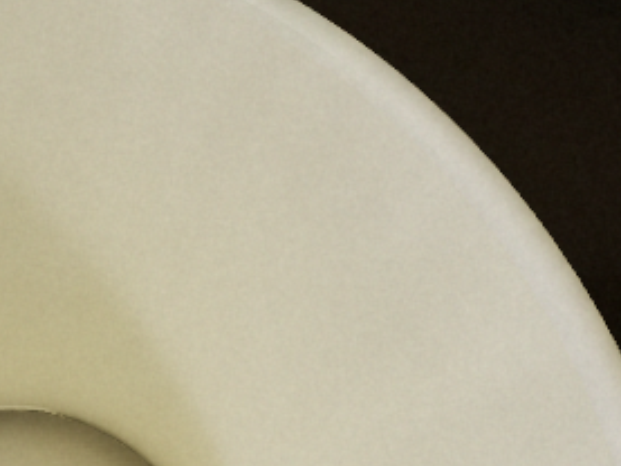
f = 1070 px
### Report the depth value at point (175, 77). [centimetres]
7.6 cm.

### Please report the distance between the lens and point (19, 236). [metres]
0.105 m.

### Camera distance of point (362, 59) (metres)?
0.066 m.

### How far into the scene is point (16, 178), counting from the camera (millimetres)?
94 mm.

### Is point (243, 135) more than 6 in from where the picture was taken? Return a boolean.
False

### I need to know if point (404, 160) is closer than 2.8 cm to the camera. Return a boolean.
False

